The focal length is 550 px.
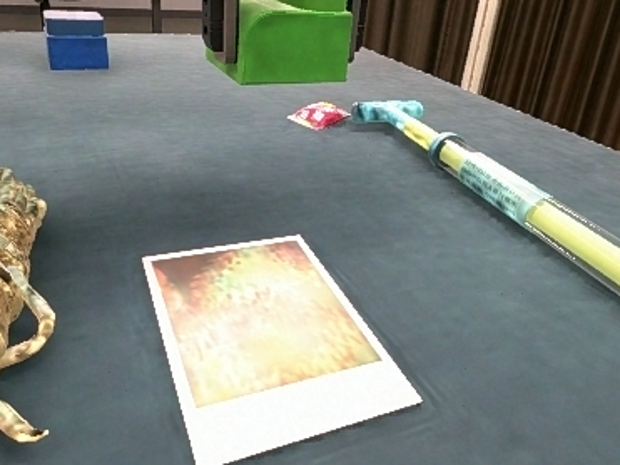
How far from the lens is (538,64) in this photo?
3.460ft

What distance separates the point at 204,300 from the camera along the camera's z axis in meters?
0.27

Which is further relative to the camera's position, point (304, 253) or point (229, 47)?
point (304, 253)

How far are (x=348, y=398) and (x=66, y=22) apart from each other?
57.3 centimetres

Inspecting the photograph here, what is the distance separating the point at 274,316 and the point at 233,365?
37 mm

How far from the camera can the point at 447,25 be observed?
1.17 metres

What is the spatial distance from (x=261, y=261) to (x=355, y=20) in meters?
0.14

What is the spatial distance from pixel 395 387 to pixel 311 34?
0.18 metres

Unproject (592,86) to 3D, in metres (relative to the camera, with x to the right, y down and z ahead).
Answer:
(0.526, -0.271, 0.974)

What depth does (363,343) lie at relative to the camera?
0.25 m

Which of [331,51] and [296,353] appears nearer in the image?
[296,353]

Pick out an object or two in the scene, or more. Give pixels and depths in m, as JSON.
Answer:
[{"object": "photo card", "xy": [261, 380], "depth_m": 0.229}, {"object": "blue block", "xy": [79, 34], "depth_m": 0.628}, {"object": "green block", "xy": [293, 17], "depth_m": 0.273}, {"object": "pink candy packet", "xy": [310, 119], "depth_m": 0.532}]

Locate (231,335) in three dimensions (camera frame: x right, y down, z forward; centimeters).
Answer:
(-3.4, 4.5, 25.2)

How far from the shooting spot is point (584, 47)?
0.97m

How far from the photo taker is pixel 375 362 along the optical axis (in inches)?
9.55

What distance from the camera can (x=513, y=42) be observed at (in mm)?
1088

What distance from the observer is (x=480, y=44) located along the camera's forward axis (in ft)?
3.75
